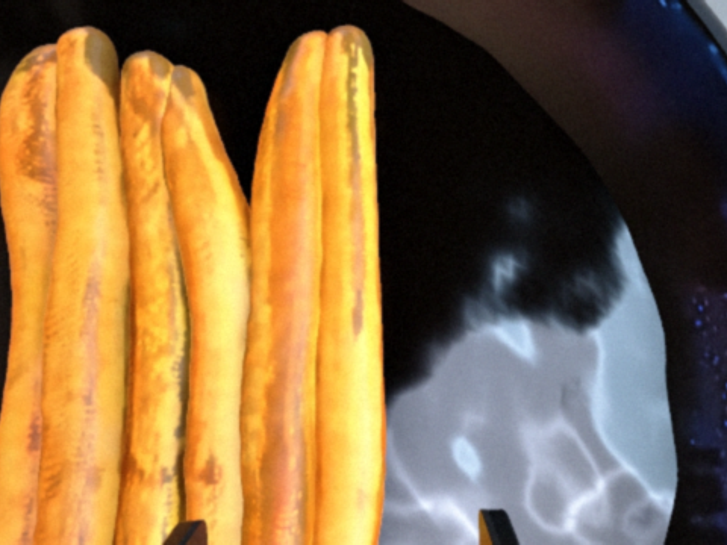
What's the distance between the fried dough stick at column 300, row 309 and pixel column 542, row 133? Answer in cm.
15.3 cm
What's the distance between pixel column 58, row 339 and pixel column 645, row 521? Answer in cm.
27.5 cm
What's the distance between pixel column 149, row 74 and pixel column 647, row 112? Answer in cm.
23.6 cm
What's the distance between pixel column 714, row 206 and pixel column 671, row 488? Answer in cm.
13.1 cm
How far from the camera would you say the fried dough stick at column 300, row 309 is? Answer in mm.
241 mm
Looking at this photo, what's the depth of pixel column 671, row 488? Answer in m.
0.245 m
